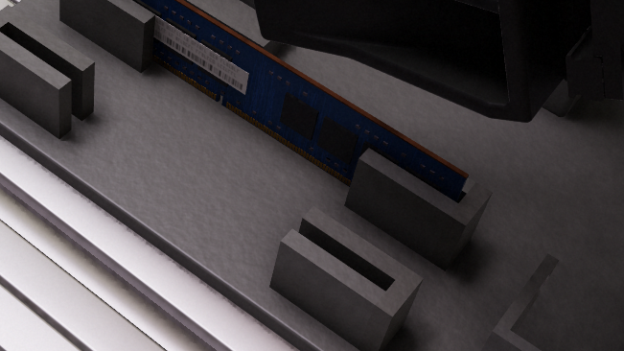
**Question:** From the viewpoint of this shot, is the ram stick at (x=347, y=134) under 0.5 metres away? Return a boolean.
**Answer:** True

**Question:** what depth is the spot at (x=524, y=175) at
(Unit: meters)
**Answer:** 0.341 metres

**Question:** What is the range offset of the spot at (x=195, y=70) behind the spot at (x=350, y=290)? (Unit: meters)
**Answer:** 0.058 metres

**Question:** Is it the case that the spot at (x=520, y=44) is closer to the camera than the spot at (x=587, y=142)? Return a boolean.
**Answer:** True

